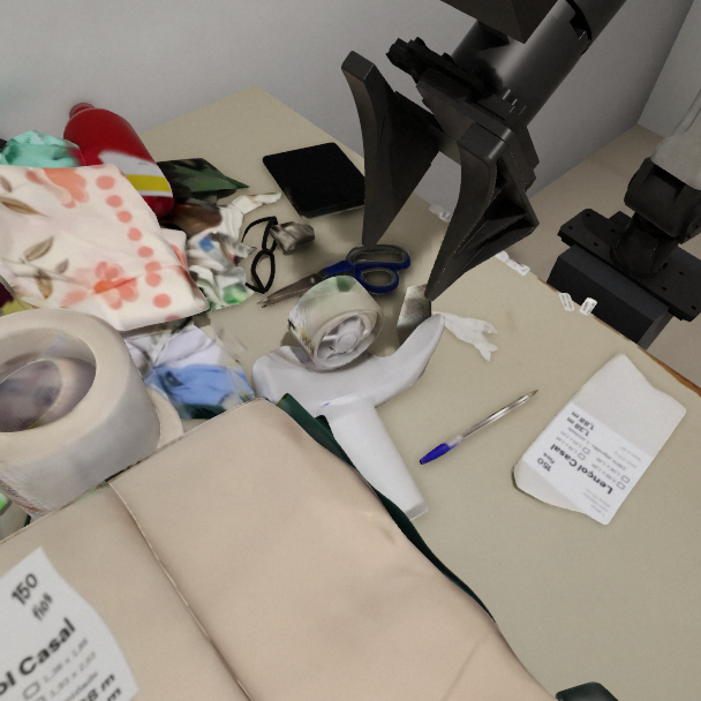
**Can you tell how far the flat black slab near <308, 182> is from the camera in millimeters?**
766 mm.

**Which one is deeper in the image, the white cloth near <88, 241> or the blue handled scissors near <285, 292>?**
The blue handled scissors.

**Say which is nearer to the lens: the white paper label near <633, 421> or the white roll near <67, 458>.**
The white roll.

